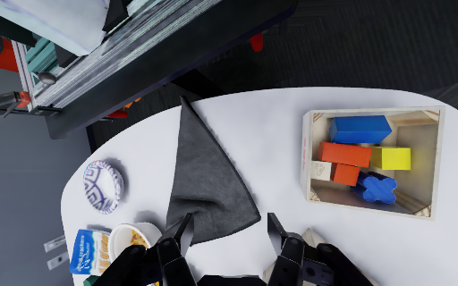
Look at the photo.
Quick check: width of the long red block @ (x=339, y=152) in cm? 2.8 centimeters
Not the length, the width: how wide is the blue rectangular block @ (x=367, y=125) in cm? 3.8 centimeters
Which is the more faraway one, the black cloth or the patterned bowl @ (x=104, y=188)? the patterned bowl
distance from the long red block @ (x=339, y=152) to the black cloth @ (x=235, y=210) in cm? 20.6 centimeters
